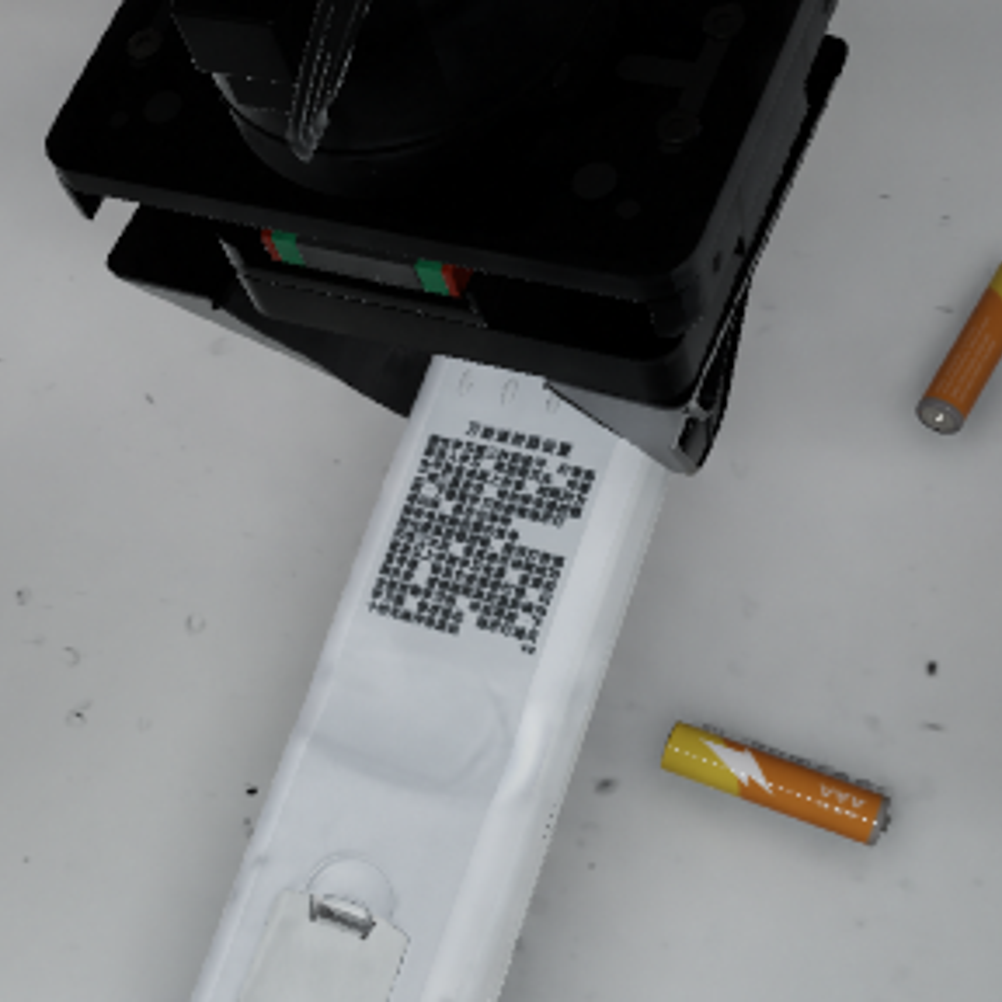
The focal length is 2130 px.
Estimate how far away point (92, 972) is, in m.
0.416
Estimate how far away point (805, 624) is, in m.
0.436
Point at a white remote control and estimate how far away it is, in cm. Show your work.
Location: (426, 742)
Endpoints: (316, 670), (573, 766)
Apparent size = √((573 − 316)² + (766 − 670)²) = 274 px
Real size ≈ 4.8 cm
Depth = focal length × real size / apparent size = 2130 × 4.8 / 274 = 37.3 cm
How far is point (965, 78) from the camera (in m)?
0.499
